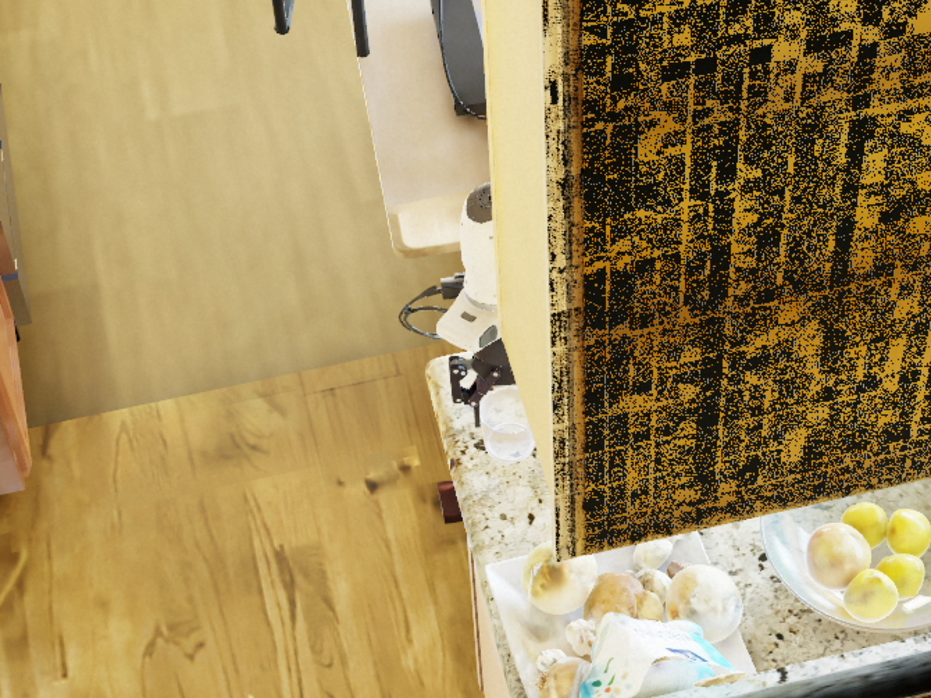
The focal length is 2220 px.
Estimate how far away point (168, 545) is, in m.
3.914
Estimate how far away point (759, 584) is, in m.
2.773
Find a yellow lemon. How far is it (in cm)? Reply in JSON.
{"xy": [908, 540], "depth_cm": 272.9}
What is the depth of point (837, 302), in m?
2.045
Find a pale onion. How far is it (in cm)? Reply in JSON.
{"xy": [714, 613], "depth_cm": 264.5}
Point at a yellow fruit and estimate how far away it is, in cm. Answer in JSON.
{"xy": [870, 604], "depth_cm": 265.9}
